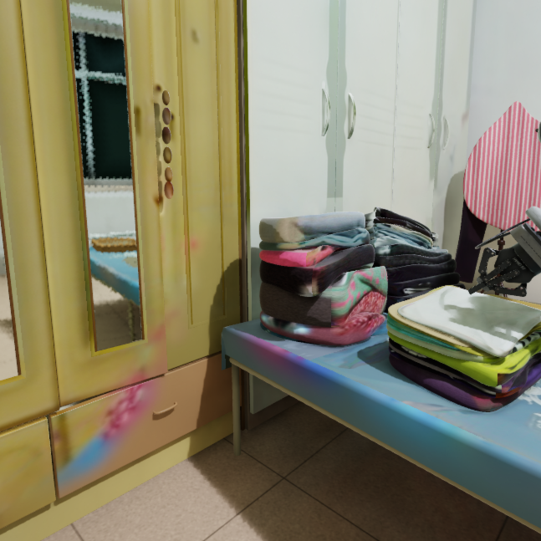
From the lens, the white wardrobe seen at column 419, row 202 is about 213 centimetres away.
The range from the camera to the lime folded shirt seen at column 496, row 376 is 75 centimetres.
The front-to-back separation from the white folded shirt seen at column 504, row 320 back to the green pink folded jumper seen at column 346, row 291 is 14 centimetres.
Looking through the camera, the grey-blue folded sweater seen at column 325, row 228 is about 111 centimetres away.
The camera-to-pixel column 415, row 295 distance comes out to 129 centimetres.
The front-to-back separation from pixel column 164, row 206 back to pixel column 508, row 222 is 111 centimetres.
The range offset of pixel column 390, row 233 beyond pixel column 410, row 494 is 19 centimetres.
